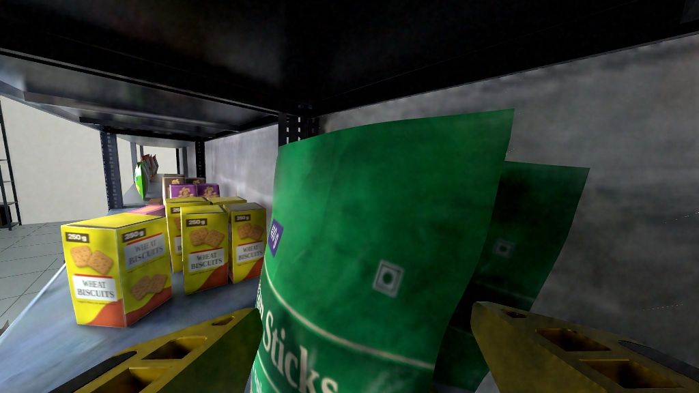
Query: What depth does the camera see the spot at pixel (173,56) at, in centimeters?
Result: 21.4 centimeters.
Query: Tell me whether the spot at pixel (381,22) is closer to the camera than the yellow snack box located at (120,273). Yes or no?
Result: Yes.
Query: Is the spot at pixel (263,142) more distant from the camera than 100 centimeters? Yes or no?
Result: No.
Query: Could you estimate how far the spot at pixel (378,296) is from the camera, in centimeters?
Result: 7.1 centimeters.
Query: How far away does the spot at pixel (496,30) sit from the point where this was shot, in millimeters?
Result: 144 millimeters.
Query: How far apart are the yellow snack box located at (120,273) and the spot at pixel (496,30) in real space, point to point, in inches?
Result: 21.2 inches.
